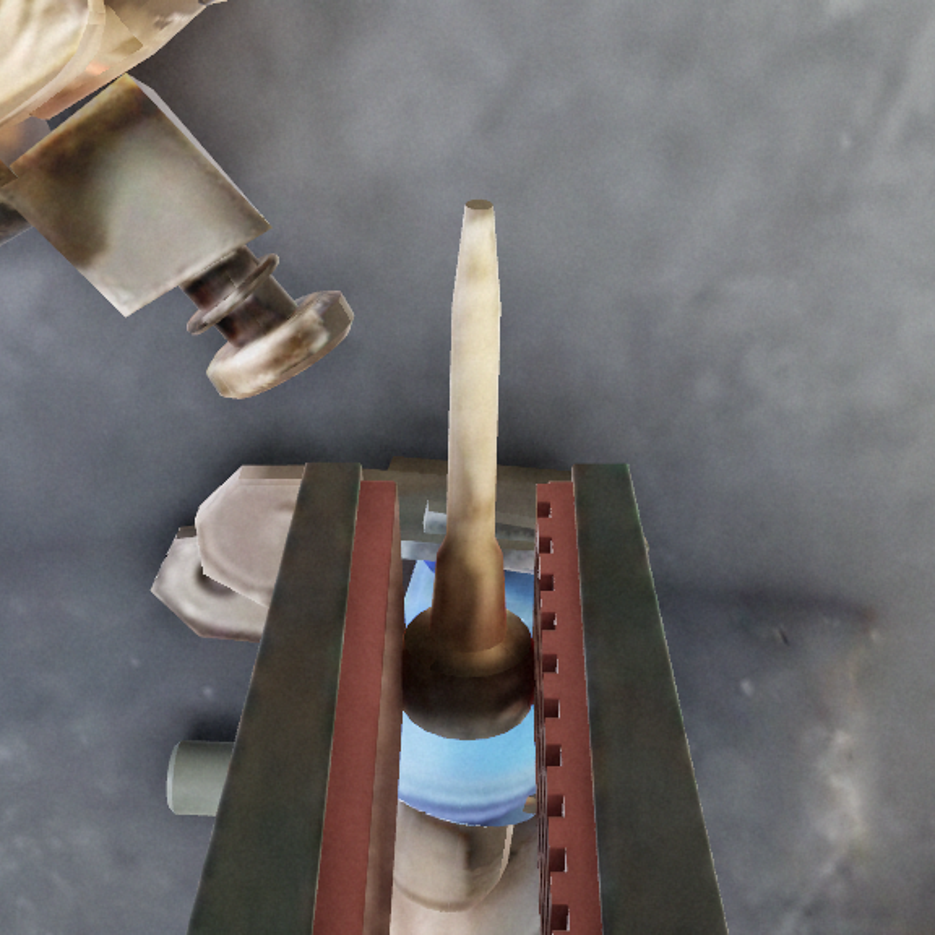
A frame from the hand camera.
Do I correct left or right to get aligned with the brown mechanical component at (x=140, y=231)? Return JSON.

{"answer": "left"}

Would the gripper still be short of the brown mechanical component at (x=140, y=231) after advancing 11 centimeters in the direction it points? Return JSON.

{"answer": false}

